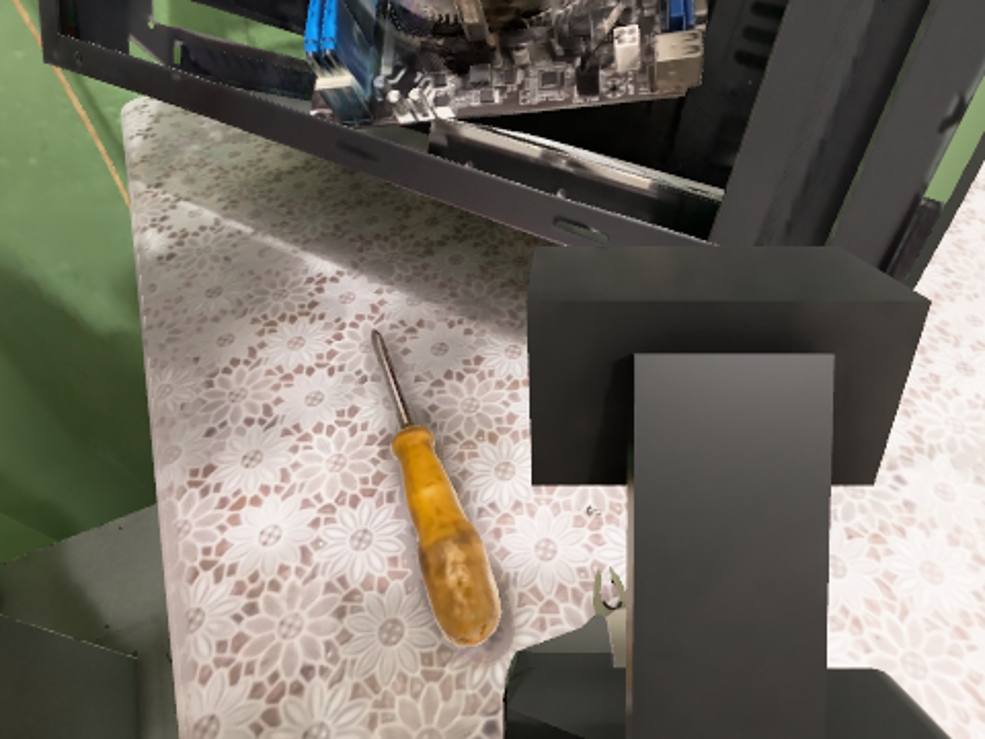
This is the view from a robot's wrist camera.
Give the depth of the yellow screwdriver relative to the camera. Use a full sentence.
From the lens, the yellow screwdriver is about 22.0 cm away.

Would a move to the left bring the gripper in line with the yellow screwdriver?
yes

